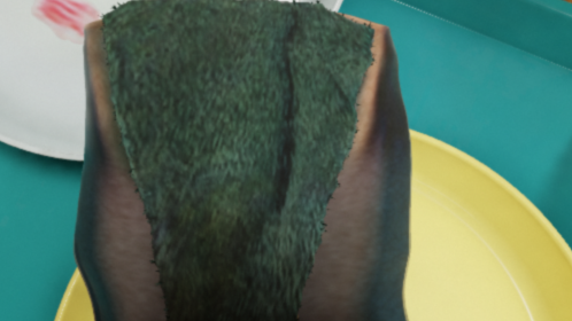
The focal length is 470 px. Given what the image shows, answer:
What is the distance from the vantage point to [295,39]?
0.082m

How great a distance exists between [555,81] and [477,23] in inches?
1.55

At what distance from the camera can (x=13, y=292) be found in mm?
163

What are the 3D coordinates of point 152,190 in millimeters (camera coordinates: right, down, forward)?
(-23, 5, 78)

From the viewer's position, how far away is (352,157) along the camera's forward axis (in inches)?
3.39

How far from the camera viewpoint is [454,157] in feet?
0.557

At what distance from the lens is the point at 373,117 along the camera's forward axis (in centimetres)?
8.9

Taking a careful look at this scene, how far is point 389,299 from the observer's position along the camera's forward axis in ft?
0.316

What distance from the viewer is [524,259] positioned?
0.577ft

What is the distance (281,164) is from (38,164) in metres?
0.137

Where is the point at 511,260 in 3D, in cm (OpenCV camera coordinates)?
(8.1, 3.7, 17.9)

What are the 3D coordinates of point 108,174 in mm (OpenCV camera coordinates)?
(-33, 3, 84)

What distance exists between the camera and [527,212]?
167mm

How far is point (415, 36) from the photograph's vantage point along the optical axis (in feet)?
0.672
